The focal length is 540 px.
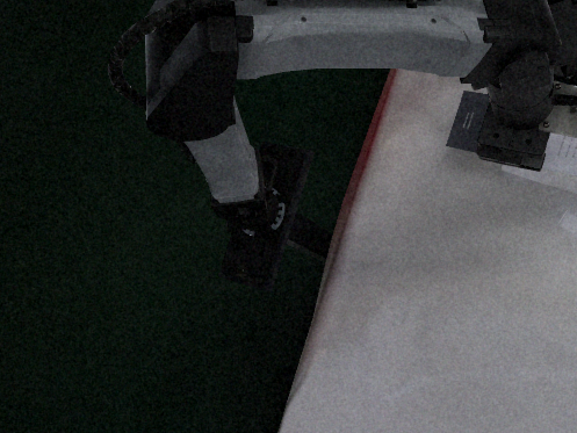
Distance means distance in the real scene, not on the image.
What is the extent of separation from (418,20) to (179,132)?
0.195 m

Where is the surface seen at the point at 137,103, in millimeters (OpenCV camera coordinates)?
(-123, -92, 432)

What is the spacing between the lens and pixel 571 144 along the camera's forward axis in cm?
60.3

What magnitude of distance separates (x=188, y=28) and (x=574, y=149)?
0.447 meters

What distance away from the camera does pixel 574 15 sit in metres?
0.419

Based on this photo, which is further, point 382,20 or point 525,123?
point 525,123

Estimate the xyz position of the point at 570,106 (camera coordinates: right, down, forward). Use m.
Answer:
(0.264, -0.104, 0.504)

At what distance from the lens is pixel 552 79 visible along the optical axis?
1.528 feet

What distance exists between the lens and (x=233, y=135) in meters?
0.485

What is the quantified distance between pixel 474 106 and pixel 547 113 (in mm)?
145

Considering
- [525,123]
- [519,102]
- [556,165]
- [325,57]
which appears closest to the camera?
[325,57]

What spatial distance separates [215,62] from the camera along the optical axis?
0.334 meters

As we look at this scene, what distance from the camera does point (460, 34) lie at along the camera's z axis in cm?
36.6

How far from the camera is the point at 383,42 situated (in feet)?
1.206

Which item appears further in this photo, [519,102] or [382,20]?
[519,102]

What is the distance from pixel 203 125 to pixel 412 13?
0.172 meters

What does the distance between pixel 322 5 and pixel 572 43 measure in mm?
208

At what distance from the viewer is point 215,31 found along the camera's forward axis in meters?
0.327

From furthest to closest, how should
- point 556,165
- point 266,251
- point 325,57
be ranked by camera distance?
point 266,251, point 556,165, point 325,57

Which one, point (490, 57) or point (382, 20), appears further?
point (490, 57)

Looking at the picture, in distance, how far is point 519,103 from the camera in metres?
0.475

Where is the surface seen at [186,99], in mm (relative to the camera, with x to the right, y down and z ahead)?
(-71, -82, 372)
